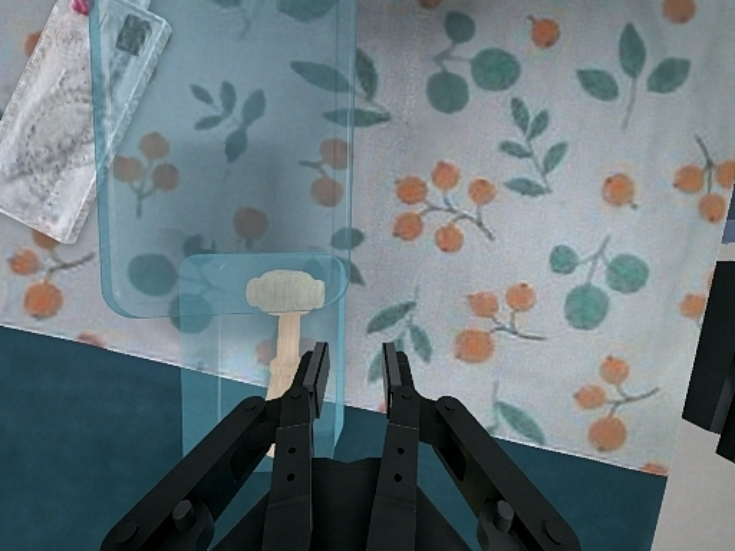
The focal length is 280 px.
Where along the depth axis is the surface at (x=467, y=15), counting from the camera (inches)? About 8.0 inches
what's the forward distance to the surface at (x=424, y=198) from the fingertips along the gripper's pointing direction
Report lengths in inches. About 3.2 inches
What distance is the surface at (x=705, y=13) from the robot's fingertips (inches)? About 14.1 inches
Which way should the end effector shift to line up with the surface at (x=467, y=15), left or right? Right
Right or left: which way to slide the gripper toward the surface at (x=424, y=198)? Right
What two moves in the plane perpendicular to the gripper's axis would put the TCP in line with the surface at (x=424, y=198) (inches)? Right by 2.0 inches / up by 3.3 inches
